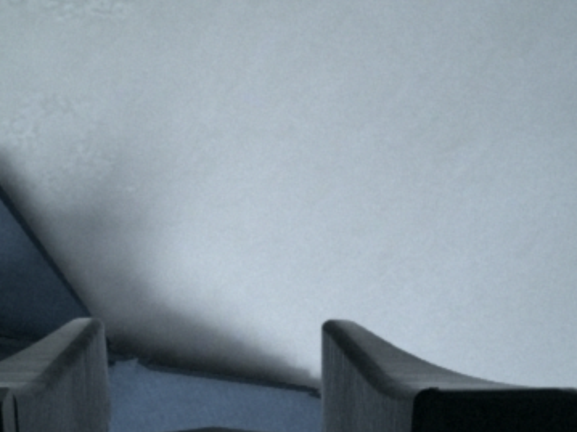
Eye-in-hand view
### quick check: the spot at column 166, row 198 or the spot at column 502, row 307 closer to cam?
The spot at column 166, row 198

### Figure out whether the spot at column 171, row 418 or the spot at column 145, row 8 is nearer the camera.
The spot at column 145, row 8

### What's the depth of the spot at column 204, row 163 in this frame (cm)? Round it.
About 28 cm

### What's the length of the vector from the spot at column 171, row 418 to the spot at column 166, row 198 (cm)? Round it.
About 9 cm

